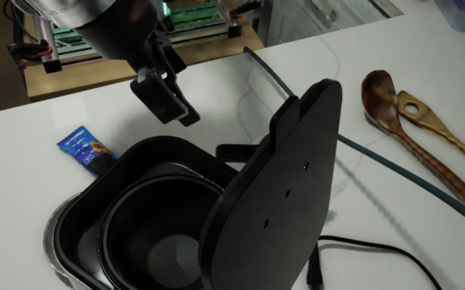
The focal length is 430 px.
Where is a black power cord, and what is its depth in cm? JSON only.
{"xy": [417, 262], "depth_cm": 58.0}
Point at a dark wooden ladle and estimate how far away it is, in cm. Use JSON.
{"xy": [379, 95], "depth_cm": 74.5}
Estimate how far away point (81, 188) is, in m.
0.620
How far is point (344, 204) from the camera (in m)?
0.635
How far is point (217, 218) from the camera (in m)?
0.160
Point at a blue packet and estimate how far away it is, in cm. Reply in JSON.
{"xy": [103, 156], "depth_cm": 64.4}
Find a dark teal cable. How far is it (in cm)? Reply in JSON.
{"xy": [445, 198], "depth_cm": 42.2}
